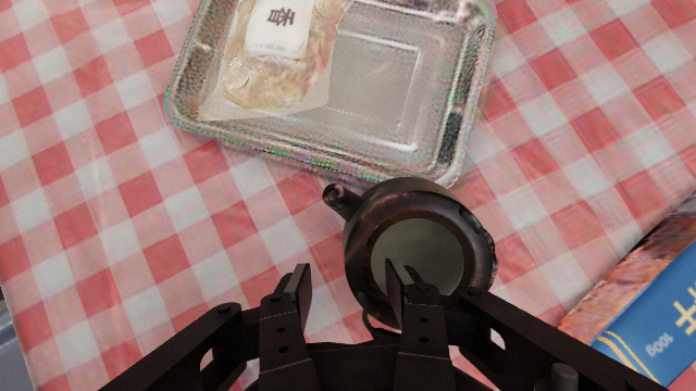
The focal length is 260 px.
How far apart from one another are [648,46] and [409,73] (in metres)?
0.210

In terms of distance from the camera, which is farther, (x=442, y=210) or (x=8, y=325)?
(x=8, y=325)

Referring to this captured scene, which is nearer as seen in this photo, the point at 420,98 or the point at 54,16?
the point at 420,98

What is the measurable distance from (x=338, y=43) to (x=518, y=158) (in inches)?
7.33

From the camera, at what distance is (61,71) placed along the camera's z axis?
0.816 feet

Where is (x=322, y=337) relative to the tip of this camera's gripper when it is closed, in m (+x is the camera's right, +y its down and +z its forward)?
(-0.021, 0.065, 0.062)

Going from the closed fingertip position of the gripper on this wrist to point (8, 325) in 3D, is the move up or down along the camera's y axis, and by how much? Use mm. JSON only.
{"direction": "down", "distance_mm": 225}

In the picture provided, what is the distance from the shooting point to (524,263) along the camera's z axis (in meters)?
0.212

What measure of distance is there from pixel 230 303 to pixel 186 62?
21.9 centimetres

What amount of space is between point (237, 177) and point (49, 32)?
240 mm

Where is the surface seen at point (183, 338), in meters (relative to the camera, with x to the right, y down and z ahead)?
(-0.053, 0.046, 0.084)

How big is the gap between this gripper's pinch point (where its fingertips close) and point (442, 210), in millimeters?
64

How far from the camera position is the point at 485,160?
0.224m

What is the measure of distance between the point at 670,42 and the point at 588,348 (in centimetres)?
32.2

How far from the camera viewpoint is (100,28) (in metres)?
0.253

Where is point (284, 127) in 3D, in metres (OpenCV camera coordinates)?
(-0.056, -0.060, 0.232)

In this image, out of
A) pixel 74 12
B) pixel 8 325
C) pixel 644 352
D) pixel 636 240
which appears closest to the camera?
pixel 644 352

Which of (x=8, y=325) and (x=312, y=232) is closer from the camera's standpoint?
(x=312, y=232)

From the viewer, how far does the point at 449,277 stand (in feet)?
0.646

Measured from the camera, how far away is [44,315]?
22.0 centimetres

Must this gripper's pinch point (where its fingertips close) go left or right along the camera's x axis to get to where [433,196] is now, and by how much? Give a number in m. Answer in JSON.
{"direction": "right", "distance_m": 0.046}

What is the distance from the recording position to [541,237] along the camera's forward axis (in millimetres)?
214

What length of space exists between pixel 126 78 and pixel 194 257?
0.180m

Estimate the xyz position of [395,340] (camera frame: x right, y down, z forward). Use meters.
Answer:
(0.014, 0.044, 0.081)

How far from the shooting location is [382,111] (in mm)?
231

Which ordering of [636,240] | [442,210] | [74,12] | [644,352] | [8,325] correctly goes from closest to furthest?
[442,210], [644,352], [636,240], [74,12], [8,325]

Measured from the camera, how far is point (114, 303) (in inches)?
8.64
